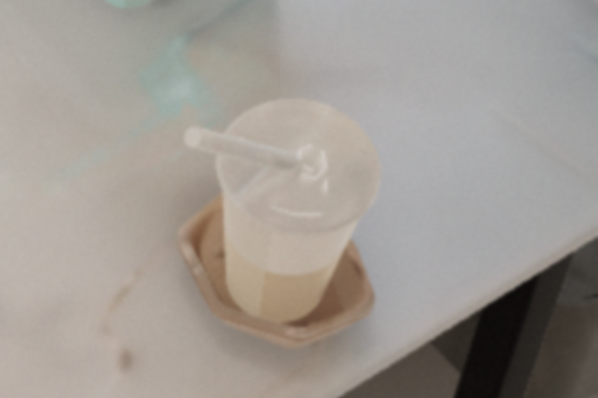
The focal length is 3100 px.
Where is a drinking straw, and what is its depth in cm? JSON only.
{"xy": [211, 138], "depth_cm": 172.2}
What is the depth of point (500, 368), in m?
2.320
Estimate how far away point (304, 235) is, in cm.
177.3
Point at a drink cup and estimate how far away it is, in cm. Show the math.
Position in the image: (334, 179)
Edges: (222, 166), (373, 166)
Size in pixels = 373 − 222 = 151 px
Real size ≈ 8.9 cm
Depth = focal length × real size / size in pixels = 3100 × 8.9 / 151 = 182.7 cm
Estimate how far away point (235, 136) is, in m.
1.811
